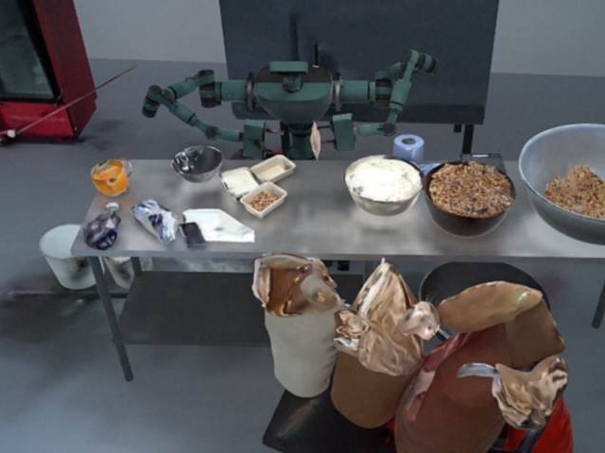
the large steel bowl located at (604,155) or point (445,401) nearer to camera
Between the large steel bowl located at (604,155) and point (445,401), the lens is nearest to point (445,401).
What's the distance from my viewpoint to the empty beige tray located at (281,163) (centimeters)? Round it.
The z-distance from the camera to the empty beige tray located at (281,163) is 328 centimetres.
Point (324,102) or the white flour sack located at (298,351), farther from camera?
For point (324,102) versus the white flour sack located at (298,351), the deeper object is point (324,102).
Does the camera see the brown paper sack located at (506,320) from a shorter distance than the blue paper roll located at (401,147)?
Yep.
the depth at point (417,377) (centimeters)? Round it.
Looking through the camera, point (417,377) is about 236 centimetres away.
